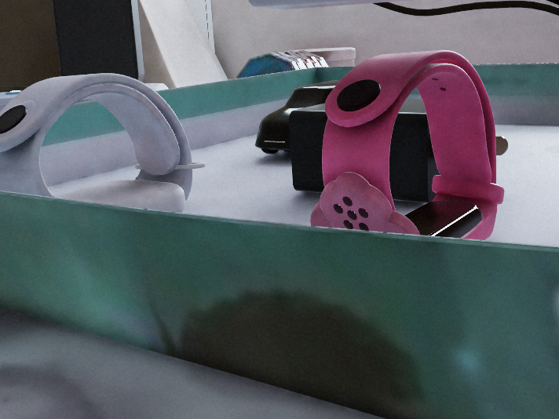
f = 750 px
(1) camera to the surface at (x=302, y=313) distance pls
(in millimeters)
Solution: ~116 millimeters
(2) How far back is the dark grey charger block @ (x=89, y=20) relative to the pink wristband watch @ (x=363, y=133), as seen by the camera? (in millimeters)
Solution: ~271 millimeters
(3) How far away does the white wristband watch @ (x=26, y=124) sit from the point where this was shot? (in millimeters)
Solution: ~192 millimeters
